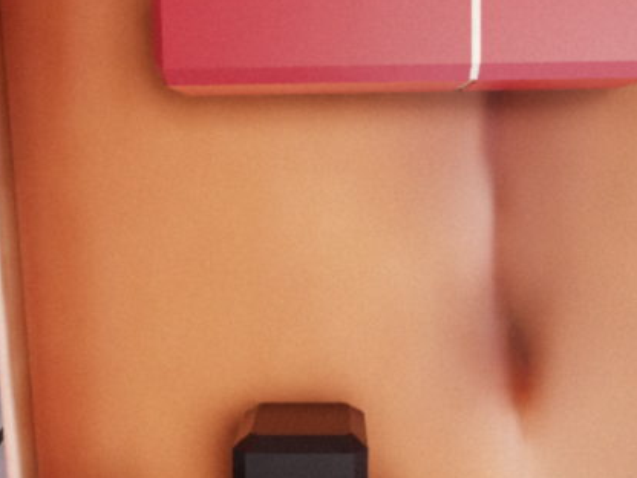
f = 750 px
1. Please tell me the depth of the spot at (x=415, y=62) as seen from the camera. Tell me briefly.
Approximately 10.7 cm.
2. What's the 3D distance the spot at (x=415, y=62) to the spot at (x=319, y=40)? Tell me briefly.
approx 1.4 cm
3. From the camera, how far is the spot at (x=337, y=52)? Tell me briefly.
About 10.7 cm from the camera.
4. Not the pixel distance, the real one: how far is the spot at (x=262, y=6) from the spot at (x=337, y=52)? Answer in a sentence.
They're about 1.3 cm apart.
5. camera to the spot at (x=204, y=9) distance pls
Tell me briefly.
Depth: 10.7 cm.
